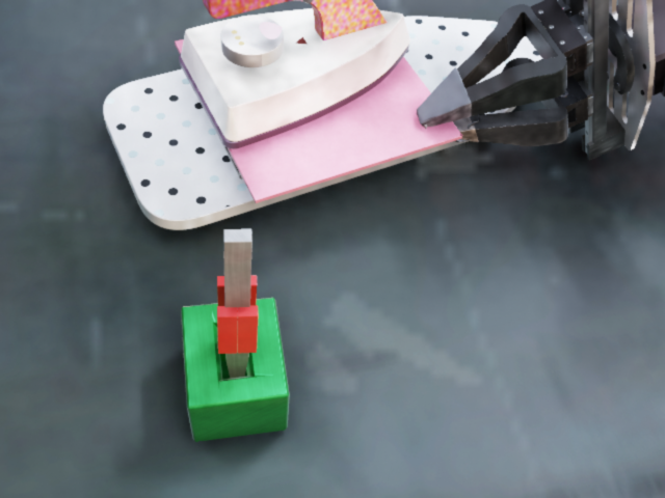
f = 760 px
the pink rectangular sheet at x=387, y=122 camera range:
41.2 cm
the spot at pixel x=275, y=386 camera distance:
33.0 cm
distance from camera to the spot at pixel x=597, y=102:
41.8 cm
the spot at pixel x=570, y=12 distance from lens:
38.9 cm
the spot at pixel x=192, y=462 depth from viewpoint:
34.6 cm
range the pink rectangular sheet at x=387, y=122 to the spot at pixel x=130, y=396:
19.5 cm
